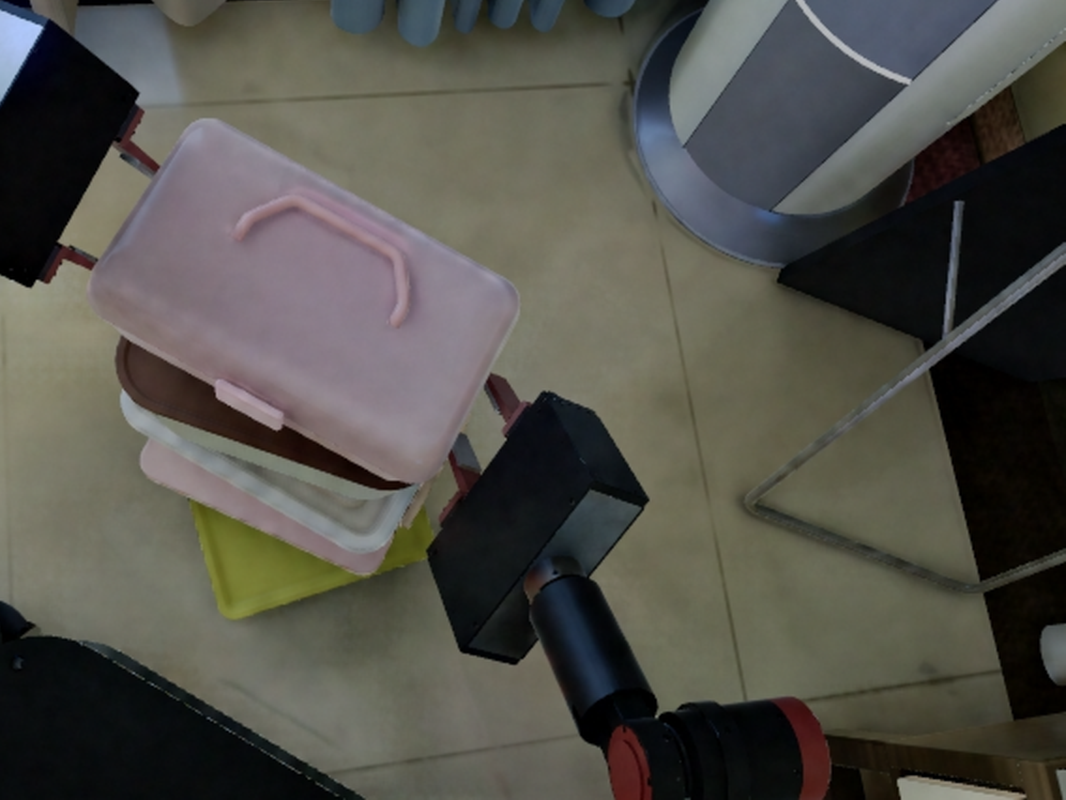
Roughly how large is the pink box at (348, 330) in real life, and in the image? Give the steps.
Real size ≈ 24.5 cm
Edge pixels: (131, 210), (474, 401)
Apparent size = sqrt((474 - 131)^2 + (401 - 210)^2) = 393 px
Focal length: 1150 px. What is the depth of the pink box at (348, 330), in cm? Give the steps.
Depth = focal length * real size / apparent size = 1150 * 24.5 / 393 = 71.7 cm
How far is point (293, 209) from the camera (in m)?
0.73
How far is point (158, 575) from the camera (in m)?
1.26
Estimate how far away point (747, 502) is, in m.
1.35
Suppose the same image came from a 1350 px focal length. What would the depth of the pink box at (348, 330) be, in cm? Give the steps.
Depth = focal length * real size / apparent size = 1350 * 24.5 / 393 = 84.2 cm
